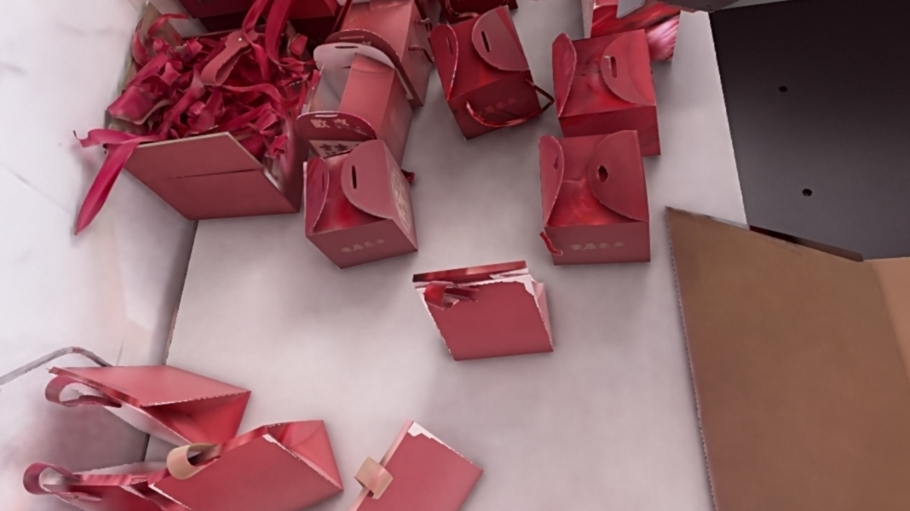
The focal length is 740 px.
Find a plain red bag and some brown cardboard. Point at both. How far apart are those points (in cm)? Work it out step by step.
Plain red bag: at (148, 399), depth ≈ 62.9 cm
Brown cardboard: at (786, 358), depth ≈ 61.1 cm
Gap across the image ≈ 53.6 cm
Depth gap = 62.9 − 61.1 = 1.8 cm
Straight-line distance = √(gap across the image² + depth gap²) = √(53.6² + 1.8²) = 53.6 cm
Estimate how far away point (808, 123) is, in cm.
114.4
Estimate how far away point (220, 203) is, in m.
0.84
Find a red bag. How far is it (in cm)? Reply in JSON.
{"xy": [419, 465], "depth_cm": 55.6}
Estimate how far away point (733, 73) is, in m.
1.23
